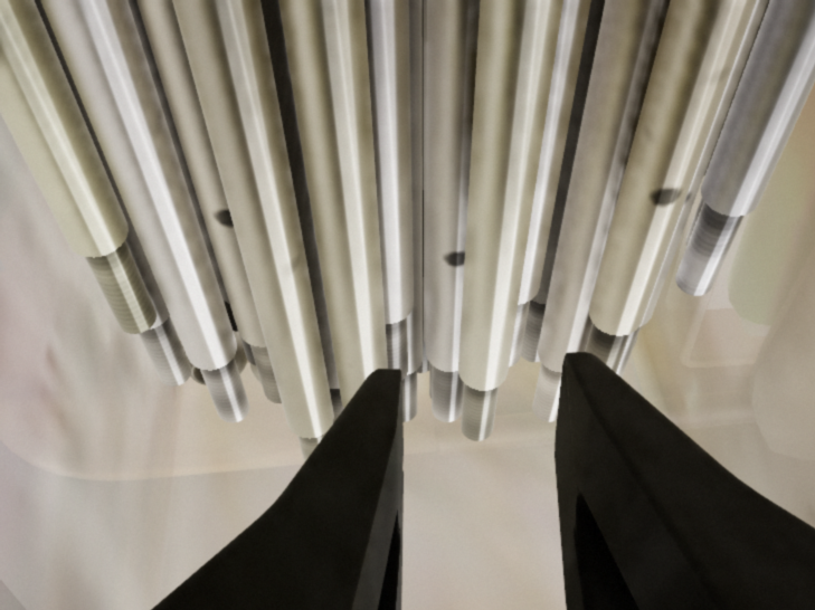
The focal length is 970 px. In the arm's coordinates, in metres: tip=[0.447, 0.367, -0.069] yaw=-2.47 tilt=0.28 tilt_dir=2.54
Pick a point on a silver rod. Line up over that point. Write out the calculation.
Silver rod: at (510, 38)
Going straight down, the gripper lands at: (452, 210)
Offset right in the picture: about 0.004 m
Offset up in the picture: about 0.032 m
Picture right, in the arm's axes = (cos(yaw), sin(yaw)) = (cos(-2.47), sin(-2.47)) = (-0.783, -0.622)
Picture up, in the arm's axes = (-sin(yaw), cos(yaw)) = (0.622, -0.783)
Move = offset right * picture right + offset up * picture up = 0.004 * (-0.783, -0.622) + 0.032 * (0.622, -0.783) = (0.017, -0.028) m
New position = tip + move = (0.447, 0.367) + (0.017, -0.028) = (0.464, 0.339) m
Distance to move = sqrt(0.017^2 + (-0.028)^2) = 0.033 m
Lined up before the move (within 0.02 m)? 0.033 >= 0.02, so no
